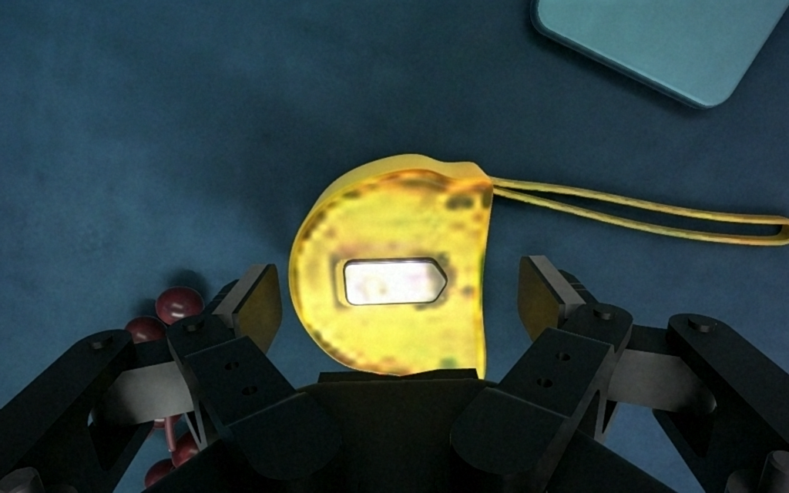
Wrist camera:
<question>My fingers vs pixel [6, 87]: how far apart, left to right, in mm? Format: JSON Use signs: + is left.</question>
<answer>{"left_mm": 133}</answer>
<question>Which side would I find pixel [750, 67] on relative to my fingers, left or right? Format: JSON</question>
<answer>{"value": "right"}</answer>
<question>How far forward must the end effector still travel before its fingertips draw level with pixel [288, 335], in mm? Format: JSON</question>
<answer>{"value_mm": 21}</answer>
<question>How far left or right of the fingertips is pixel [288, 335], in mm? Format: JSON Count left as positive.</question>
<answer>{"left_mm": 45}</answer>
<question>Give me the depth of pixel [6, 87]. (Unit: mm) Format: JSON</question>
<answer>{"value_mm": 153}</answer>
